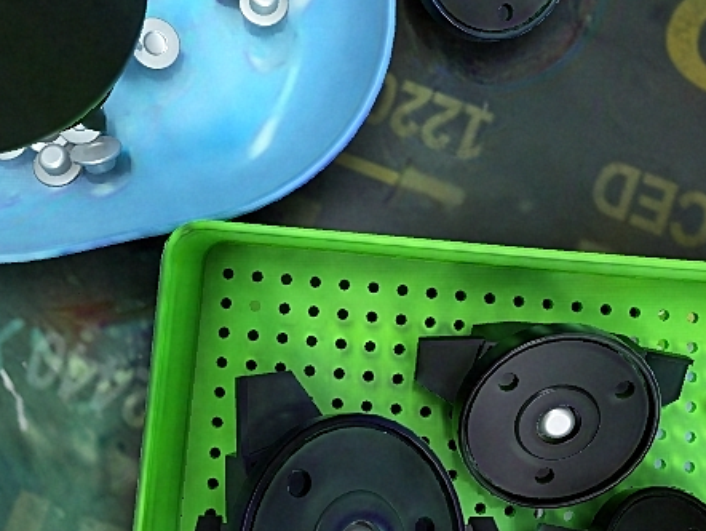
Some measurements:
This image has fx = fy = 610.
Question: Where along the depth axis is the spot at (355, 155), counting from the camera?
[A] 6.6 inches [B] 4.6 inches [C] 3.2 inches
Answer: [A] 6.6 inches

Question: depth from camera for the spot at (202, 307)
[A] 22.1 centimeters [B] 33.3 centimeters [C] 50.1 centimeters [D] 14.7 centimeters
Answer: [D] 14.7 centimeters

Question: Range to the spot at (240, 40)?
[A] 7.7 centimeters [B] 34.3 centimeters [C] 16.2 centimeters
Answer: [C] 16.2 centimeters

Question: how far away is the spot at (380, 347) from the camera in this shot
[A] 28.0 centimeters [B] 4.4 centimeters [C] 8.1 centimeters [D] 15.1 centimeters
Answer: [D] 15.1 centimeters

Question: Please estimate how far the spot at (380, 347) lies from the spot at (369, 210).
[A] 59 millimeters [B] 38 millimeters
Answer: [B] 38 millimeters

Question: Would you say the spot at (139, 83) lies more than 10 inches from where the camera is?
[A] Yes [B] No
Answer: [B] No

